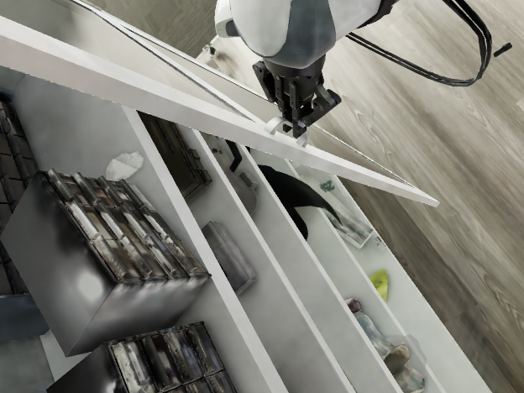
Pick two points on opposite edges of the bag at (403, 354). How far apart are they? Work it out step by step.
True span ~ 8.7 cm
Opposite edges: (388, 353), (425, 356)
Span in the image = sqrt((425 - 388)**2 + (356 - 353)**2) = 37 px
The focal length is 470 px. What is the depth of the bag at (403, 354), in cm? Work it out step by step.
Distance = focal length * true span / span in the image = 470 * 8.7 / 37 = 110.5 cm
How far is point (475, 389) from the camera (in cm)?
135.8
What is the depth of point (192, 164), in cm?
100.5
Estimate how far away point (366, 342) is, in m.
0.999
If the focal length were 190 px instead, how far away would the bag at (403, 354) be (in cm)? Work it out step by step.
Distance = focal length * true span / span in the image = 190 * 8.7 / 37 = 44.7 cm
